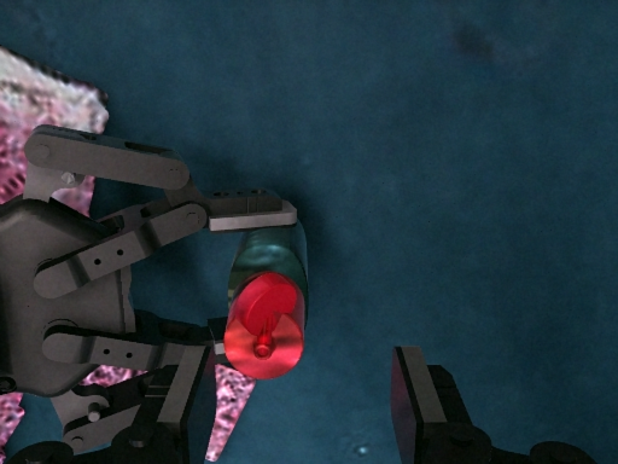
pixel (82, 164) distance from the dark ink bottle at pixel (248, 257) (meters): 0.070
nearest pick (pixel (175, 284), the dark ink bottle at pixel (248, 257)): dark ink bottle at pixel (248, 257)
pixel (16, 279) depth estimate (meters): 0.246
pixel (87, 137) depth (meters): 0.254
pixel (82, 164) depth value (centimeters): 24.0
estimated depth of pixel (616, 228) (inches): 12.9
